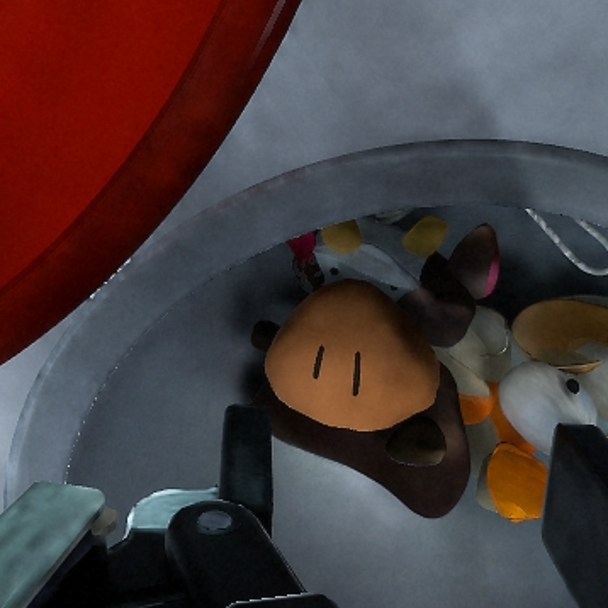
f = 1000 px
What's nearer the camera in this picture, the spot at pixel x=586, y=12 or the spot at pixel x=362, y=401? The spot at pixel x=586, y=12.
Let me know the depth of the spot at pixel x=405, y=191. 16.6 cm.
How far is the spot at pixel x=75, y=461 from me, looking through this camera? 20.1 cm.
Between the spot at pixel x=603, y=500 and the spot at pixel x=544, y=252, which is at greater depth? The spot at pixel x=544, y=252.
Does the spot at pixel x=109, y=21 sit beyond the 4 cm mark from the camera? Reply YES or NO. YES.
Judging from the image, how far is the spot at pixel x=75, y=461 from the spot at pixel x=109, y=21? 12.5 cm.
